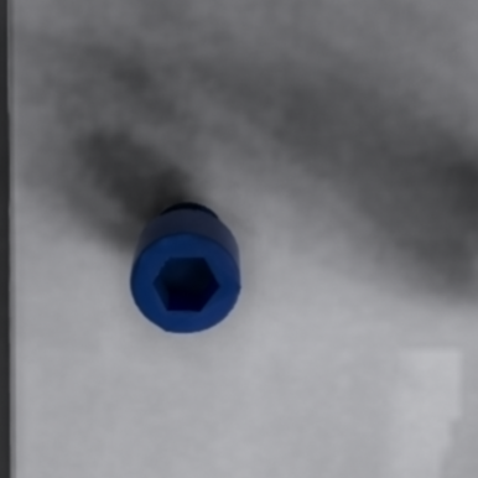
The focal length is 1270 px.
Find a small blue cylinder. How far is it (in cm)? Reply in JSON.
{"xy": [203, 278], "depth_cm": 15.1}
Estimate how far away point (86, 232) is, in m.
0.16
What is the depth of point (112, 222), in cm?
16.0
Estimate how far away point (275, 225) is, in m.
0.16
